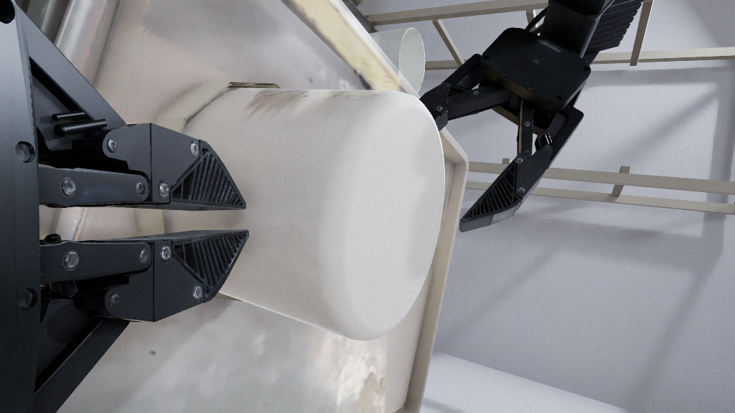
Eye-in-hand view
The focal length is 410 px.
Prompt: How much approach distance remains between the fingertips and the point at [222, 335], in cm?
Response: Approximately 12.4 cm

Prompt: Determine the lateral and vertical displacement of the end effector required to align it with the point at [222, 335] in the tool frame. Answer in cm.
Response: Left 5.5 cm, down 9.1 cm

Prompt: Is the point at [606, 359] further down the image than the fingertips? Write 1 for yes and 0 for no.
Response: 1

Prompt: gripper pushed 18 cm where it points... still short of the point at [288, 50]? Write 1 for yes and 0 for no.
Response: 0

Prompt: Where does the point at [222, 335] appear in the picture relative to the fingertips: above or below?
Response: Below

